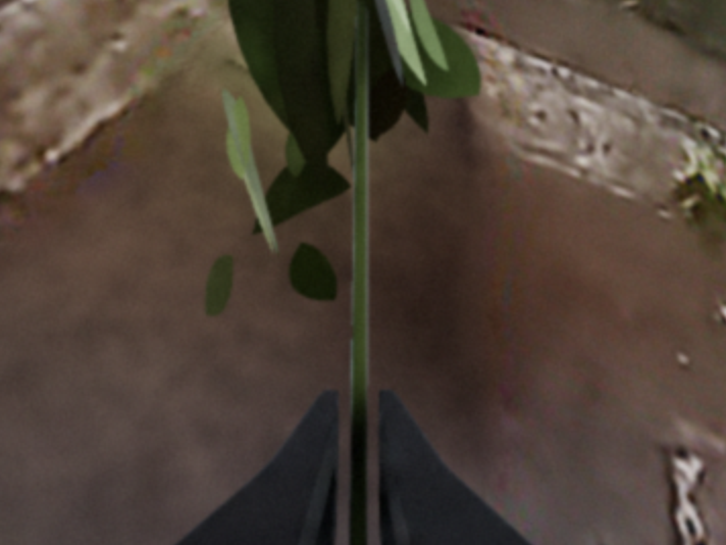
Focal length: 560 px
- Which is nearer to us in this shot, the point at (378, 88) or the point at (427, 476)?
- The point at (427, 476)
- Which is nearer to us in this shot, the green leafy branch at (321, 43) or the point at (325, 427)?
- The point at (325, 427)
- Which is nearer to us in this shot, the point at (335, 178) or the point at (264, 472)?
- The point at (264, 472)
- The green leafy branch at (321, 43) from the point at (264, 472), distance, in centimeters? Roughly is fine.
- 13 centimetres
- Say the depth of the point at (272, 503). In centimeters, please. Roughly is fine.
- 7 centimetres
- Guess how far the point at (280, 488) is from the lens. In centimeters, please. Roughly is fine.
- 7 centimetres
